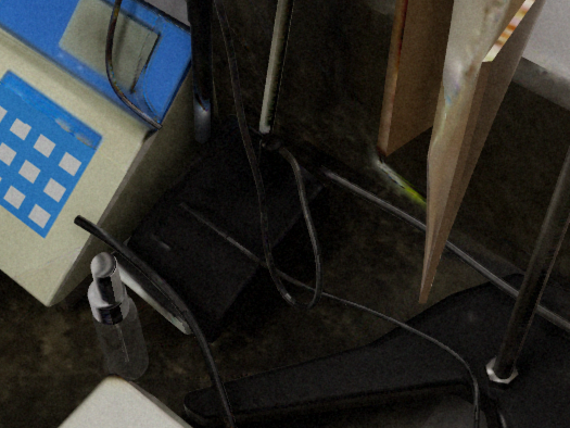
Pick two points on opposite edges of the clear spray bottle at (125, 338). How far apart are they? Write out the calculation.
Real size ≈ 2.5 cm
Edges: (101, 346), (143, 333)
Apparent size = √((143 - 101)² + (346 - 333)²) = 44 px
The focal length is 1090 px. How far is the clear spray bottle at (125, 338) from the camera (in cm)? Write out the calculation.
Distance = focal length × real size / apparent size = 1090 × 2.5 / 44 = 61.9 cm
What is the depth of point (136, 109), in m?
0.640
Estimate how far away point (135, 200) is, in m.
0.669
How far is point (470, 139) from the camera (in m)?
0.188
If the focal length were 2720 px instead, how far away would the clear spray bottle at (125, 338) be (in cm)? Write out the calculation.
Distance = focal length × real size / apparent size = 2720 × 2.5 / 44 = 154.5 cm
